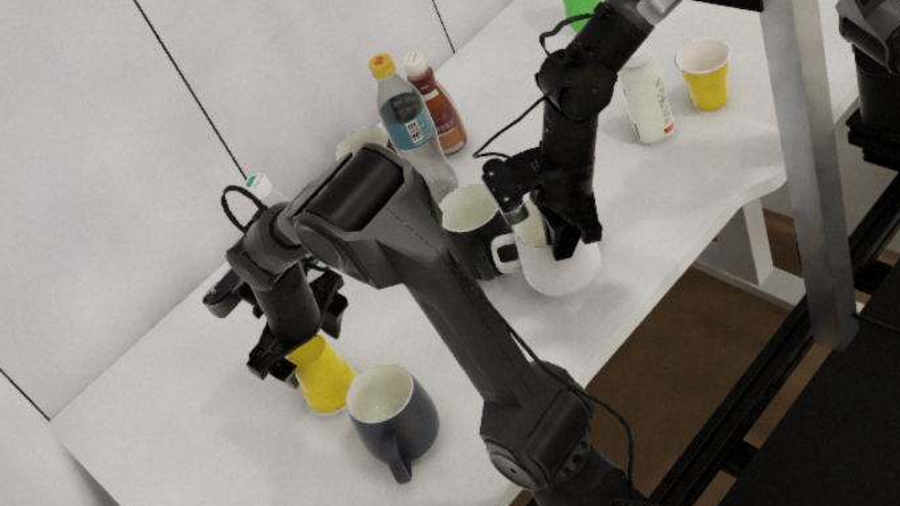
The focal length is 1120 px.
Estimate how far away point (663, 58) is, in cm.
161.7
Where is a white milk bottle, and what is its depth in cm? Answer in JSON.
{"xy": [647, 122], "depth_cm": 146.9}
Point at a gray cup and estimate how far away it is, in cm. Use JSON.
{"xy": [399, 427], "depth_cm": 120.4}
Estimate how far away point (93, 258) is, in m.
1.455
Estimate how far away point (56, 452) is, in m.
1.381
